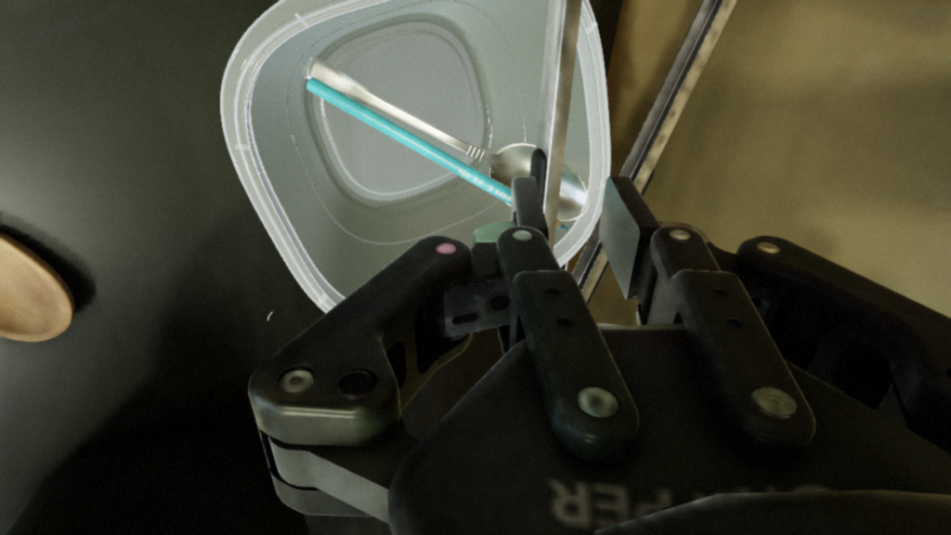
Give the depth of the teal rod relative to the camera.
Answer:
10.7 in
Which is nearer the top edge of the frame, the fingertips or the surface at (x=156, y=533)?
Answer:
the fingertips
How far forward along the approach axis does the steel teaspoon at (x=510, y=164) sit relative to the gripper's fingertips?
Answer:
4.4 in
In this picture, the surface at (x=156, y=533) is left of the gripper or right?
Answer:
left
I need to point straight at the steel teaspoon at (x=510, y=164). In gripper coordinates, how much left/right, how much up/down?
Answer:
left 0.4 in, down 1.1 in
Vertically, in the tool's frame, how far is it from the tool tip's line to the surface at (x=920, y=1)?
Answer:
up 2.1 in
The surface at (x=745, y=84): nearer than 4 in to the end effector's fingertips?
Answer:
no
